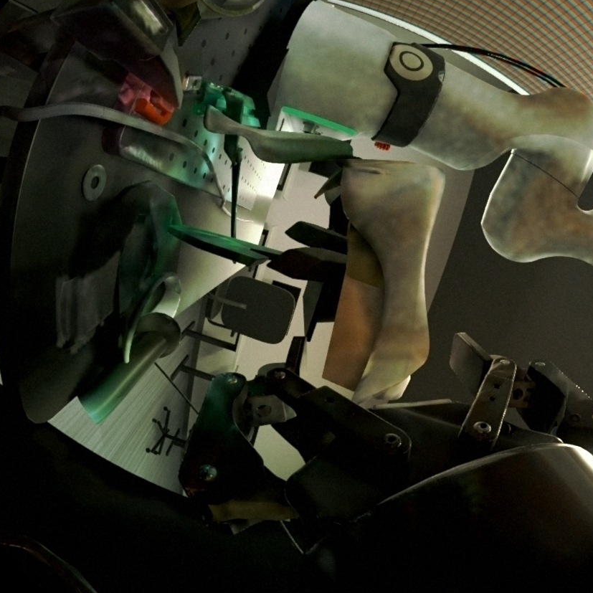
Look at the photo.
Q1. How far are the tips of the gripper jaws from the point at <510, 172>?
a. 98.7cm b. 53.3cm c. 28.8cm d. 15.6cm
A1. c

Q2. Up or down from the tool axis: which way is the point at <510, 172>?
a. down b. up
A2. b

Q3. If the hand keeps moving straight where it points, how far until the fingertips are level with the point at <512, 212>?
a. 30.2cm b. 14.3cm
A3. b

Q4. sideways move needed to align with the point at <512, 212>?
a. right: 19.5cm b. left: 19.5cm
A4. a

